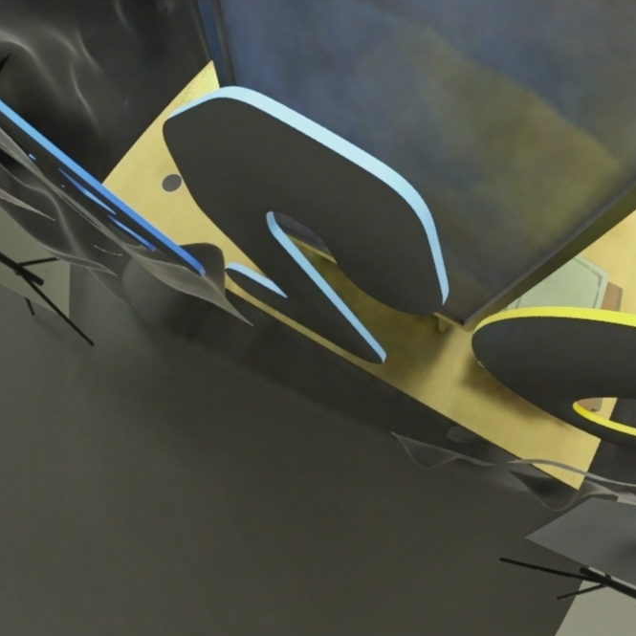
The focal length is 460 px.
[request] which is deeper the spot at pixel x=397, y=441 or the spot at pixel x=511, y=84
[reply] The spot at pixel x=397, y=441 is further away.
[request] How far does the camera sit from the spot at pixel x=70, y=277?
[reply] Approximately 1652 millimeters.
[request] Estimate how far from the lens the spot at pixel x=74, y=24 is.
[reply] The depth is 988 millimeters.
